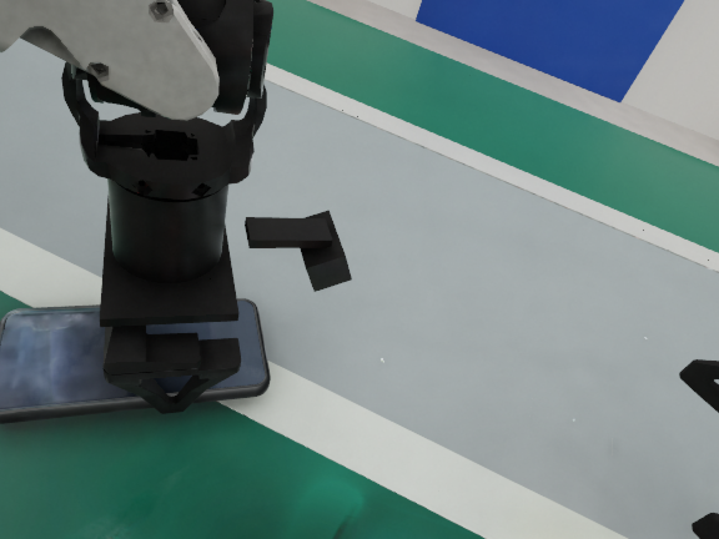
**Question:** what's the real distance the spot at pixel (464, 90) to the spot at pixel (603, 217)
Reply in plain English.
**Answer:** The estimated distance from the spot at pixel (603, 217) to the spot at pixel (464, 90) is 12.6 in.

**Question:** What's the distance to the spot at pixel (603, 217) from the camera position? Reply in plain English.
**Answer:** Along the camera's viewing axis, the spot at pixel (603, 217) is 26.3 in out.

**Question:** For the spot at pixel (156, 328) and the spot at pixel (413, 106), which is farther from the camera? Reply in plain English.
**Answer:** Given the spot at pixel (156, 328) and the spot at pixel (413, 106), the farther one from the lens is the spot at pixel (413, 106).

